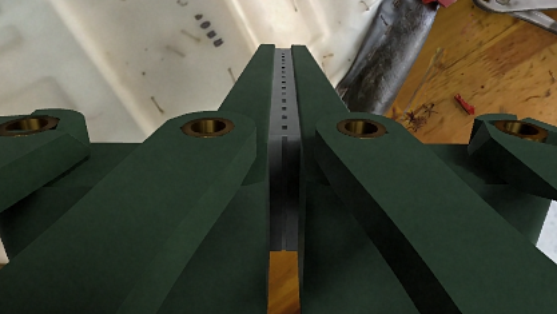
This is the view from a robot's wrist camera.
1. What is the Euclidean distance between point (189,251) and point (63,70) (inches)?
7.3
2. Quick one: depth of point (115,35) (inches)?
7.0
3. Does point (104,135) appear closer to the camera than point (28,305) in this picture?
No
4. Can you tell me whether point (189,251) or point (63,70) is closer to the camera?
point (189,251)
